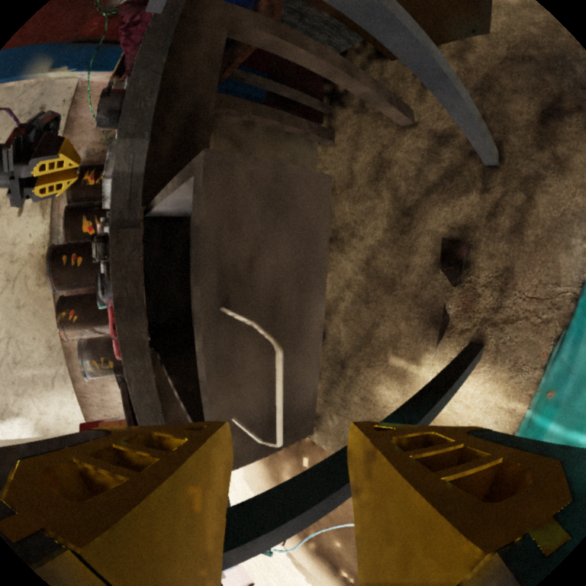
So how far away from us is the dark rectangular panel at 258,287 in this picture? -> Approximately 13.1cm.
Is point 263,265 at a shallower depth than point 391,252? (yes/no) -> Yes
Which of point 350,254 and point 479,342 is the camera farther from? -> Point 350,254 is more distant.
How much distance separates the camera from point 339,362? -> It's 101.1cm away.
